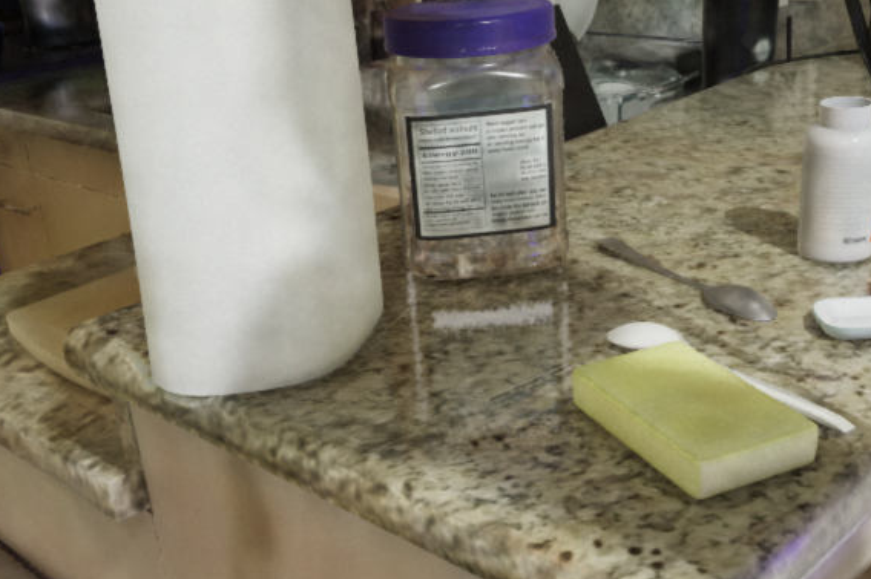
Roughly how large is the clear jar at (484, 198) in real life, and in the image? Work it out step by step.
Physical size ≈ 14.6 cm
Edges: (473, 56), (490, 275)
Apparent size = √((490 - 473)² + (275 - 56)²) = 220 px
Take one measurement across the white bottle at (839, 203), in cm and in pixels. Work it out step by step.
Physical size ≈ 11.0 cm
Edges: (835, 263), (848, 96)
Apparent size = √((848 - 835)² + (263 - 96)²) = 168 px
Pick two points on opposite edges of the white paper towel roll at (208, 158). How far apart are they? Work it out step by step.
Physical size ≈ 14.5 cm
Edges: (122, 169), (366, 139)
Apparent size = √((366 - 122)² + (169 - 139)²) = 246 px
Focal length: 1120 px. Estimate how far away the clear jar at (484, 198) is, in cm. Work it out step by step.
Distance from the camera = focal length · physical size / apparent size = 1120 · 14.6 / 220 = 74.3 cm
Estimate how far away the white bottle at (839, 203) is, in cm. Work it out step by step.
Distance from the camera = focal length · physical size / apparent size = 1120 · 11.0 / 168 = 73.3 cm
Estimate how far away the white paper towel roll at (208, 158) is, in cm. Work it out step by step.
Distance from the camera = focal length · physical size / apparent size = 1120 · 14.5 / 246 = 66.0 cm
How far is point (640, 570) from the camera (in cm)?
46.5
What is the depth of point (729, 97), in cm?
120.9
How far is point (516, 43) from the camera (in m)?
0.71
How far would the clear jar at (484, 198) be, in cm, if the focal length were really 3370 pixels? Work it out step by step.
Distance from the camera = focal length · physical size / apparent size = 3370 · 14.6 / 220 = 223.6 cm
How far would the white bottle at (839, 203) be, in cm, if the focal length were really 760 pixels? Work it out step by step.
Distance from the camera = focal length · physical size / apparent size = 760 · 11.0 / 168 = 49.8 cm
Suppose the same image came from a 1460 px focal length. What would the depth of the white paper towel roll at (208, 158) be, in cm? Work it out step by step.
Distance from the camera = focal length · physical size / apparent size = 1460 · 14.5 / 246 = 86.1 cm
